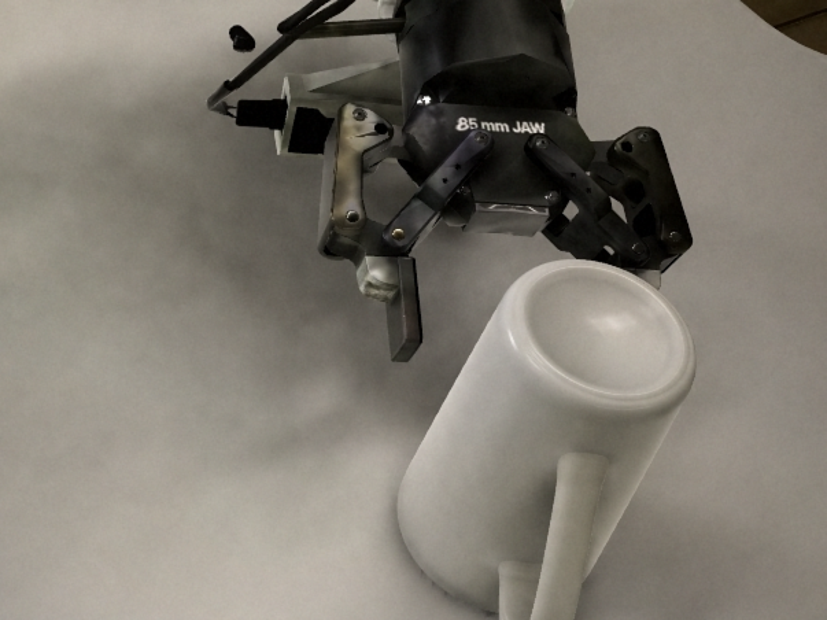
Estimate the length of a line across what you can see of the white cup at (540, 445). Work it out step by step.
Actual size ≈ 14.4 cm
Edge pixels: (464, 602), (626, 270)
Size in the image = √((626 - 464)² + (602 - 270)²) = 369 px
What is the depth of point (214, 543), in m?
0.47
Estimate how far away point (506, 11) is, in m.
0.49
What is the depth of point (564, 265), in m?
0.42
